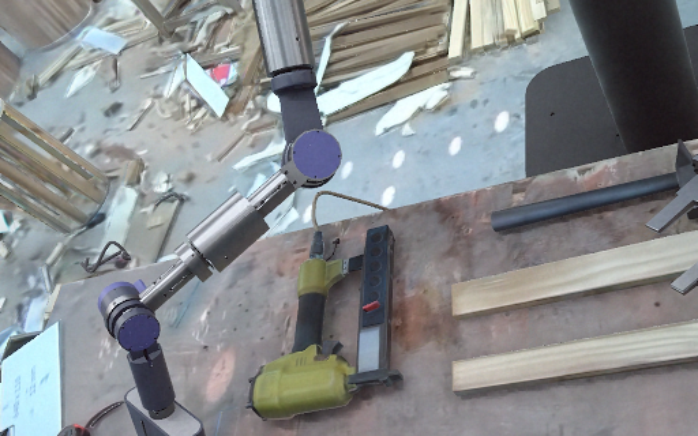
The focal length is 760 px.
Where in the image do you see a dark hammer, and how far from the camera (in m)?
(535, 217), 1.120 m

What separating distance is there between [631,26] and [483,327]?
0.550 m

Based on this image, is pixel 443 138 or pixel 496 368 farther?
pixel 443 138

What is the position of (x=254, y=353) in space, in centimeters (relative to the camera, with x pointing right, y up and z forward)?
(-16.0, -22.9, 127.7)

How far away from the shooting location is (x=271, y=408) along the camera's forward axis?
3.700ft

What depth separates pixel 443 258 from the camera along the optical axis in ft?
3.902

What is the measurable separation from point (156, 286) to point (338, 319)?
32.3 centimetres

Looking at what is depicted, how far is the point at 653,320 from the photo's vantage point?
97.1 centimetres

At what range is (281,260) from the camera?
53.78 inches

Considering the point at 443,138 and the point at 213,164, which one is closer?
the point at 443,138

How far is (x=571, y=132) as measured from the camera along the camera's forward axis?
1656mm

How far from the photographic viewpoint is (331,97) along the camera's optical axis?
2747 millimetres

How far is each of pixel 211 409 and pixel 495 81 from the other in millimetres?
1583

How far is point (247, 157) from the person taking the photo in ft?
9.069

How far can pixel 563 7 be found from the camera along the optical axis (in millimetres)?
2483

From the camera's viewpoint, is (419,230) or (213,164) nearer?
(419,230)

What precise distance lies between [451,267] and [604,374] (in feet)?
0.970

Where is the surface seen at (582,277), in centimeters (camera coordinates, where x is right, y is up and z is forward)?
(31.9, -8.1, 103.3)
